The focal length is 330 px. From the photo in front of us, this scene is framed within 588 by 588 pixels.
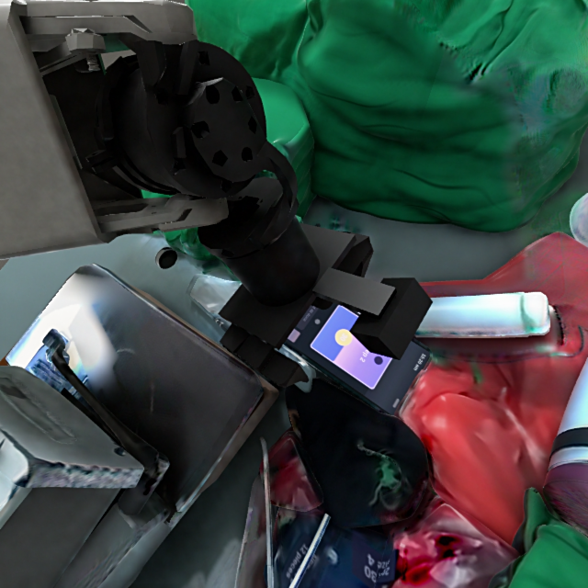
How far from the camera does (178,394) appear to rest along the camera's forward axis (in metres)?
0.266

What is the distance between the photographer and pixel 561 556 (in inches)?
7.50

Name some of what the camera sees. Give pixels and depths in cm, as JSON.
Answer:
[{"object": "white charger cord", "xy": [299, 575], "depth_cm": 21.8}, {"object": "white small bottle", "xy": [491, 322], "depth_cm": 27.5}]

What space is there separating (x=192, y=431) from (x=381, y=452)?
14.8cm

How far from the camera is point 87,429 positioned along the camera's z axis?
0.652ft

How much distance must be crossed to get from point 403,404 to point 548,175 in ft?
0.862

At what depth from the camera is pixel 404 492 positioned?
23.1 cm

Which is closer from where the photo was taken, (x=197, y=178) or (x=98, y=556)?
(x=197, y=178)

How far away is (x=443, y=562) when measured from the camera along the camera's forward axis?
8.31 inches

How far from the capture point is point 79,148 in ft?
0.639

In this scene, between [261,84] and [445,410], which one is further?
[261,84]

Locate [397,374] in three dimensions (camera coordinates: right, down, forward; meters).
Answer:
(0.099, 0.077, 0.313)

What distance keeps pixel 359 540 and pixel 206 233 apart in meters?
0.247

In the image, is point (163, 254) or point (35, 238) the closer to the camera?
point (35, 238)

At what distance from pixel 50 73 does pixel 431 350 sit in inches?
13.85

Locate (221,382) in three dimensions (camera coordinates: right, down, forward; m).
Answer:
(-0.059, 0.072, 0.266)

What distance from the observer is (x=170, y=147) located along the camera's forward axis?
133mm

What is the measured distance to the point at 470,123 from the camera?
282 mm
